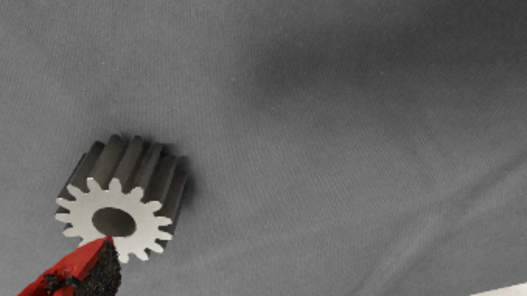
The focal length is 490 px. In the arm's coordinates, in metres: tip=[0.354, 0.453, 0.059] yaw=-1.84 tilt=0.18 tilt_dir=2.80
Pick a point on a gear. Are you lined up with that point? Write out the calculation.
Gear: at (118, 183)
Going straight down, the gripper lands at: (335, 75)
Gap right in the image: about -0.073 m
Gap up in the image: about -0.024 m
Image right, in the arm's axes = (cos(yaw), sin(yaw)) = (cos(-1.84), sin(-1.84)) = (-0.266, -0.964)
Image up, in the arm's axes = (-sin(yaw), cos(yaw)) = (0.964, -0.266)
Move = gap right * image right + gap up * image up = -0.073 * (-0.266, -0.964) + (-0.024) * (0.964, -0.266) = (-0.004, 0.077) m
Goal = tip + move = (0.354, 0.453) + (-0.004, 0.077) = (0.350, 0.530) m
Length of the move = sqrt((-0.004)^2 + 0.077^2) = 0.077 m
Lined up (within 0.02 m)? 0.077 >= 0.02, so no
